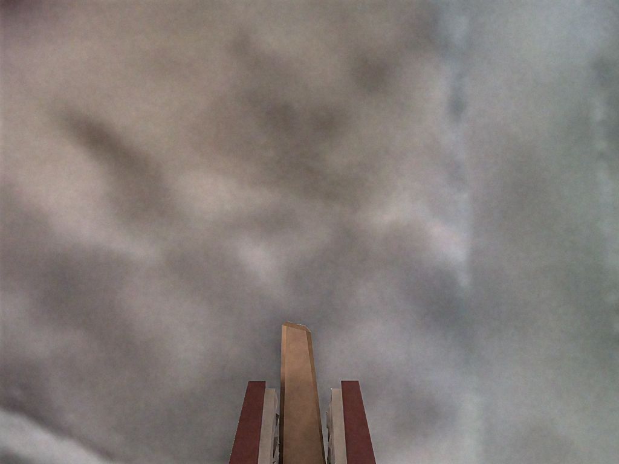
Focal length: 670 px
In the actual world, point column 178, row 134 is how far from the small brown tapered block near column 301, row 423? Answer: about 8.0cm
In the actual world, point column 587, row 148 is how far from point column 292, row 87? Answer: about 7.9cm
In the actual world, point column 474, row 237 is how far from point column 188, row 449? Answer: about 8.9cm
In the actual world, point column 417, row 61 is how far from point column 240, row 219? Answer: about 6.3cm
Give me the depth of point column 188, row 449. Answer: about 16.4cm
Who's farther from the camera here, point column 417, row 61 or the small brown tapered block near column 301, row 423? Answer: point column 417, row 61
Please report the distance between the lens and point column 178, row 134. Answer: about 17.2cm
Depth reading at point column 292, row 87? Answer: about 17.5cm
